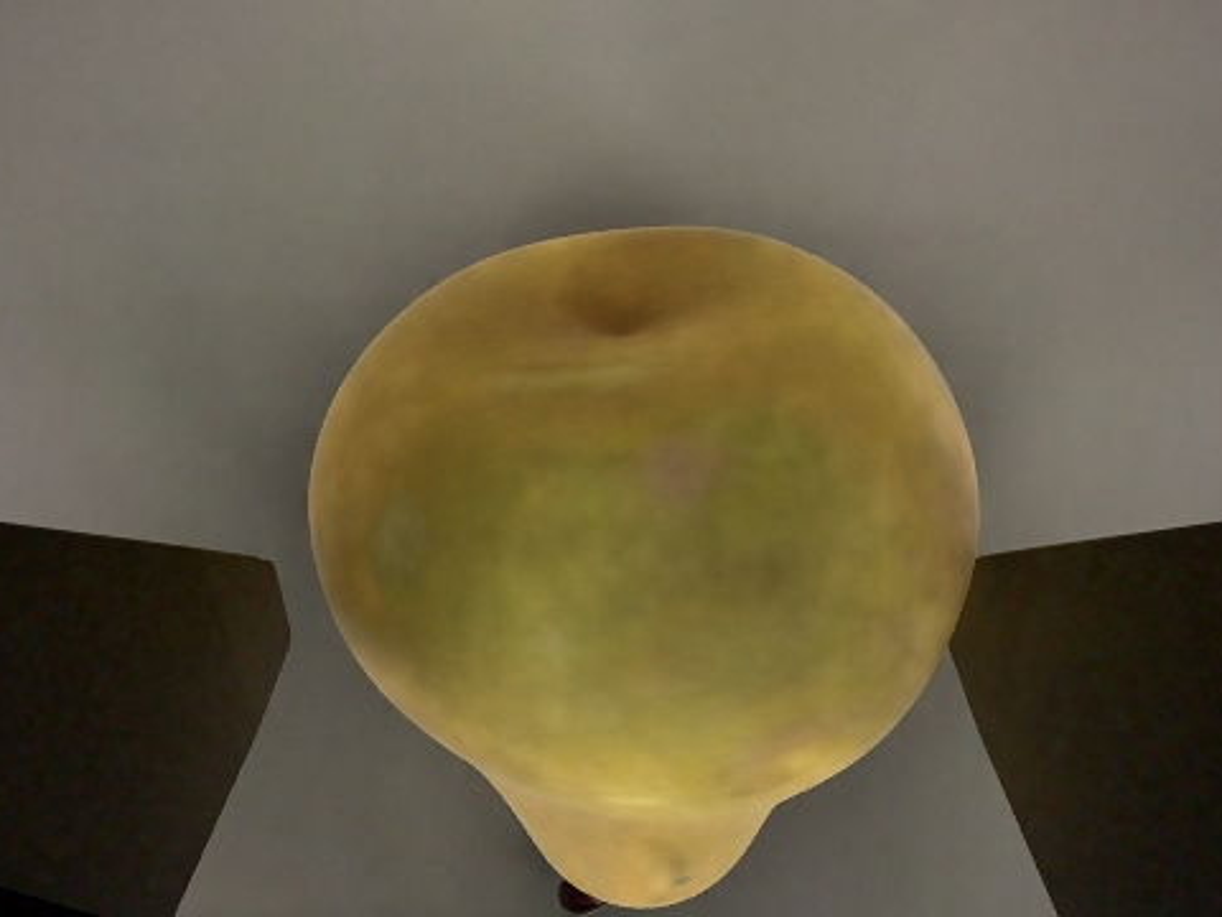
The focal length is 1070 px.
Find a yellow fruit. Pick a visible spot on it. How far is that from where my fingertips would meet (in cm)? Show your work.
Where the fingertips would meet: pixel (618, 596), depth ~ 11.7 cm
Yellow fruit: pixel (777, 559), depth ~ 8.9 cm
Forward = object depth - fingertip depth = 8.9 - 11.7 = -2.8 cm
Right of the fingertips ~ 1.4 cm
Down from the fingertips ~ -0.7 cm
Straight-line distance = sqrt(forward**2 + right**2 + down**2) = sqrt((-2.8)**2 + 1.4**2 + (-0.7)**2) = 3.2 cm
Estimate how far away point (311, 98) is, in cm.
15.0
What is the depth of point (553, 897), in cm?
17.0
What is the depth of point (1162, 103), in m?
0.150
